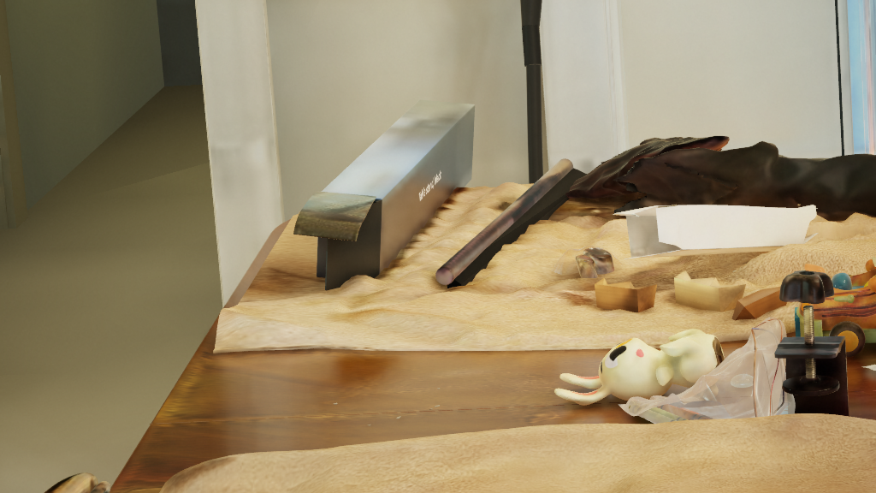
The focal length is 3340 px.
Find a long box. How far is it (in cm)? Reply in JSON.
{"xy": [351, 245], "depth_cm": 303.0}
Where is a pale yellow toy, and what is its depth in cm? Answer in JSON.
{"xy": [638, 363], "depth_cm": 262.4}
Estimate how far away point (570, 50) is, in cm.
441.3
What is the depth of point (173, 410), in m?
2.72
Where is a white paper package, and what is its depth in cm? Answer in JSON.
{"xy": [695, 227], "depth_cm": 292.4}
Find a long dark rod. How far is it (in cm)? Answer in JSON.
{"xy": [525, 216], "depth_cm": 320.6}
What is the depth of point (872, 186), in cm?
309.4
